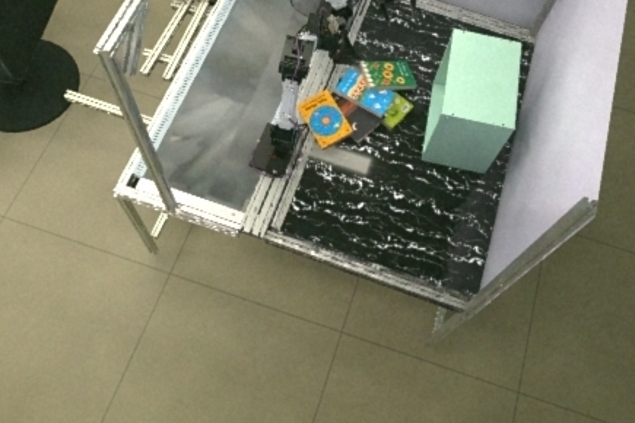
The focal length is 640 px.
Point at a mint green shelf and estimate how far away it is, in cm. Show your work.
Pixel: (466, 132)
Edges: (461, 168), (487, 36)
Size in the image = sqrt((487 - 461)^2 + (168 - 36)^2) = 135 px
Actual size: about 48.5 cm
Distance = focal length * actual size / size in the image = 640 * 48.5 / 135 = 229.9 cm
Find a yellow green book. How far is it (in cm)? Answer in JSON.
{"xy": [403, 108], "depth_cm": 243.5}
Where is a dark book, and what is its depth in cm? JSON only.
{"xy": [352, 111], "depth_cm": 239.8}
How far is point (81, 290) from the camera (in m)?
2.775
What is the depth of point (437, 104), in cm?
246.6
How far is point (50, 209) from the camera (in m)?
2.924
